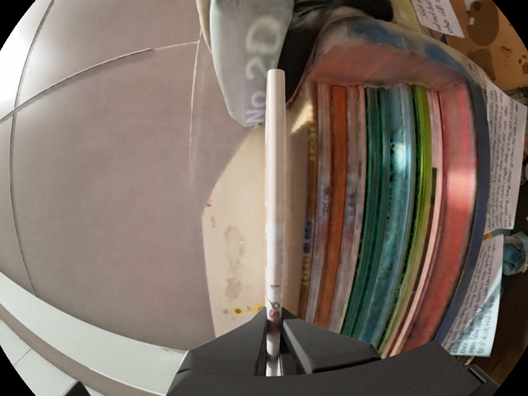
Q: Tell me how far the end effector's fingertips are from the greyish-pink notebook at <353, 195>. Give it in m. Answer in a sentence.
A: The straight-line distance between the gripper tips and the greyish-pink notebook at <353, 195> is 0.09 m.
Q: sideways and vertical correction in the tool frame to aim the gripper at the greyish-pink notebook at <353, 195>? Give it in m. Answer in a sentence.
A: To center the greyish-pink notebook at <353, 195> on the tool axis, the gripper moves 0.05 m to the right and 0.07 m up.
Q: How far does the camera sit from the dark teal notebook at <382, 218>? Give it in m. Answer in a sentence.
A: The dark teal notebook at <382, 218> has a depth from the camera of 0.12 m.
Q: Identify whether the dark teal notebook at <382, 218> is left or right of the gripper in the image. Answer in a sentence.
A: Horizontally, the dark teal notebook at <382, 218> is offset from the gripper to the right.
